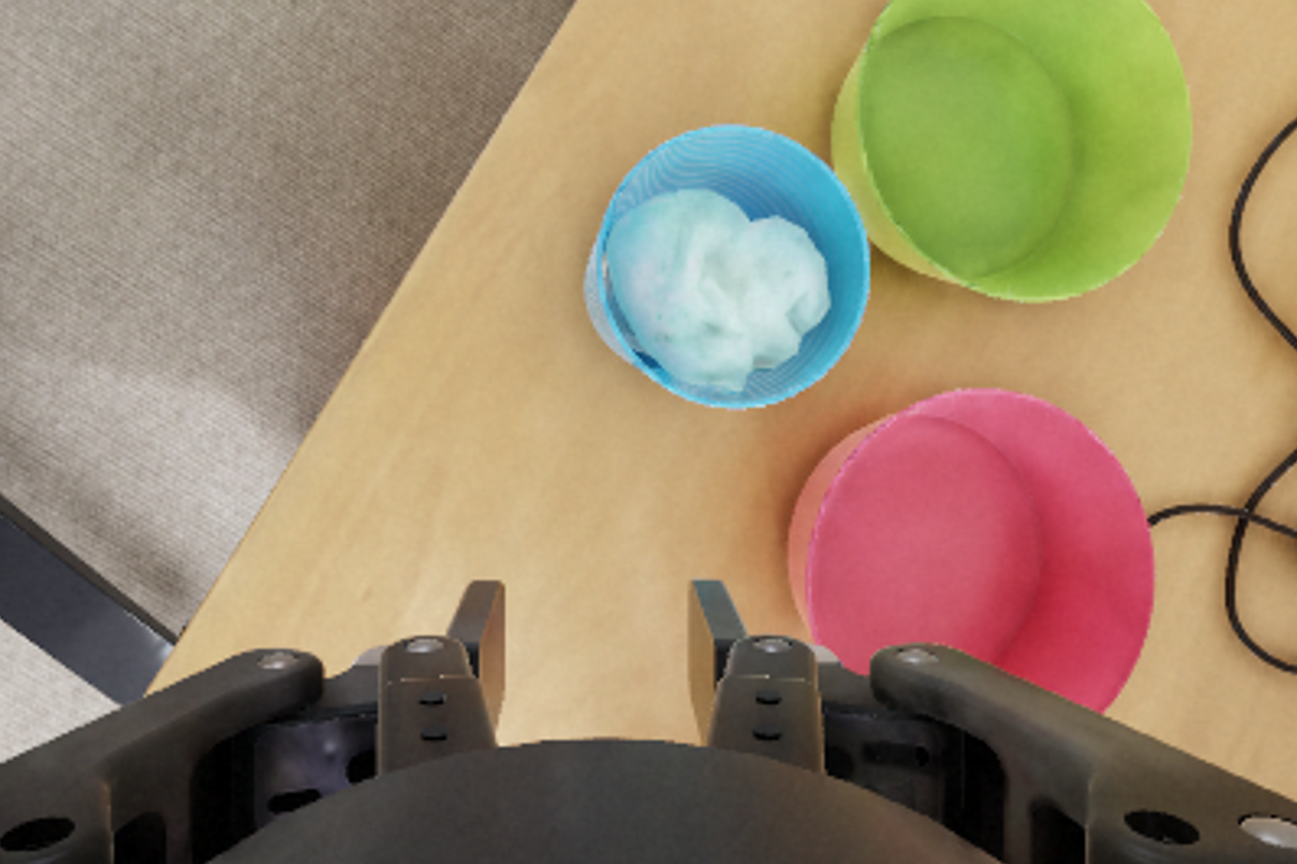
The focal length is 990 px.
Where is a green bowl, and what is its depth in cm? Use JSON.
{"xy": [985, 122], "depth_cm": 36.6}
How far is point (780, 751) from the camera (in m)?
0.10
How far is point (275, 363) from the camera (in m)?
1.03
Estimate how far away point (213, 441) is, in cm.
101.6
